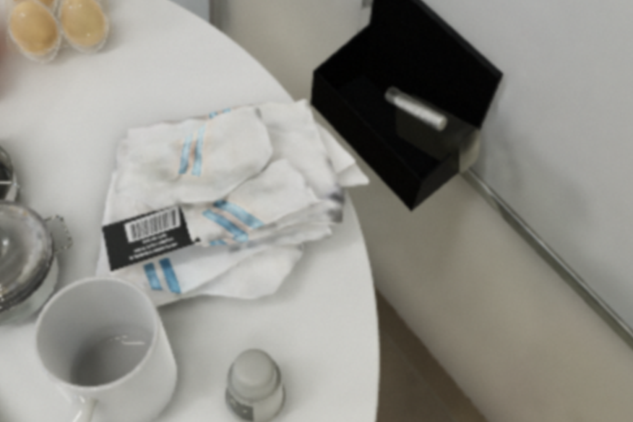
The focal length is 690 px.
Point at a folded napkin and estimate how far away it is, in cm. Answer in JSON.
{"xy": [237, 216], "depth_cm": 53.8}
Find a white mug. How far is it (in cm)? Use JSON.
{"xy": [120, 359], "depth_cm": 53.0}
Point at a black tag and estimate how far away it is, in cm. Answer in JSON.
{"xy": [138, 239], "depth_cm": 53.6}
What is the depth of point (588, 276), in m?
0.753
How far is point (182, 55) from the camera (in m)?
0.698
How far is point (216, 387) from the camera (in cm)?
52.8
